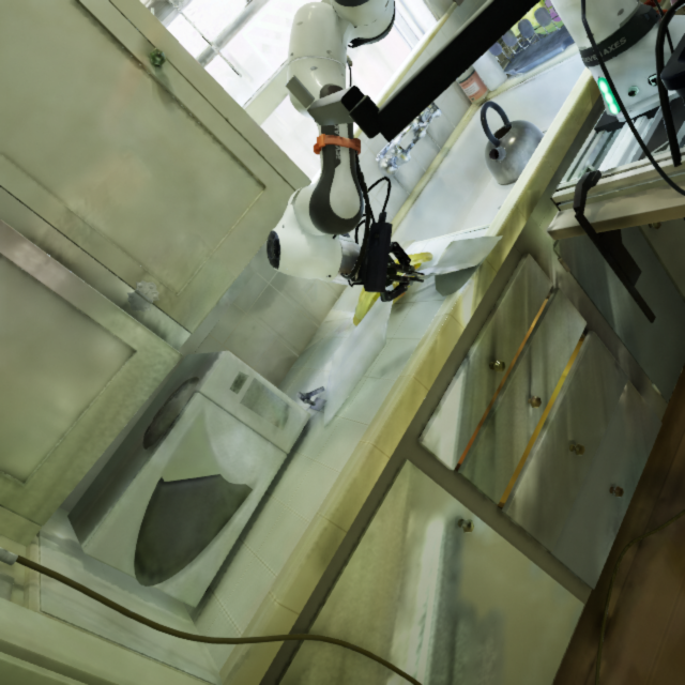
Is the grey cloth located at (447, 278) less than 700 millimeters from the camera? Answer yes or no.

no

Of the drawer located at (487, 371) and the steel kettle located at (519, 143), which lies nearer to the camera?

the drawer

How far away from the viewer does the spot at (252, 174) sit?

around 1106 millimeters

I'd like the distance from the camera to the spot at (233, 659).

around 865 millimeters

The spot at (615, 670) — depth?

around 1275 millimeters

